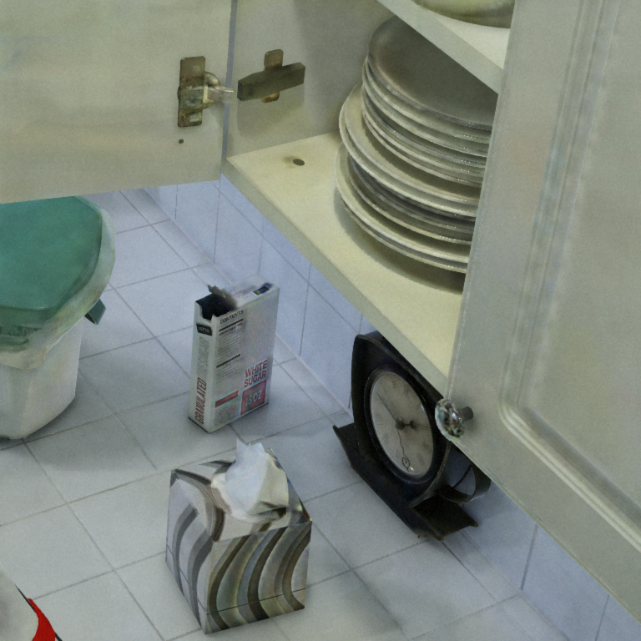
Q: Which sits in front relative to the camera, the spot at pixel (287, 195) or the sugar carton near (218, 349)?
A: The spot at pixel (287, 195)
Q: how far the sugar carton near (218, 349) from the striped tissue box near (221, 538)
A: ~1.0 ft
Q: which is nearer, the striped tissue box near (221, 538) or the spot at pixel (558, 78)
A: The spot at pixel (558, 78)
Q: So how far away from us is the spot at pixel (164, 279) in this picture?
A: ~7.1 ft
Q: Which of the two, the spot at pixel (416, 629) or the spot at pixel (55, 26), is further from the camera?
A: The spot at pixel (416, 629)
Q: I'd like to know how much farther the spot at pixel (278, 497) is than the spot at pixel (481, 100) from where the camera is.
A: ~1.0 ft
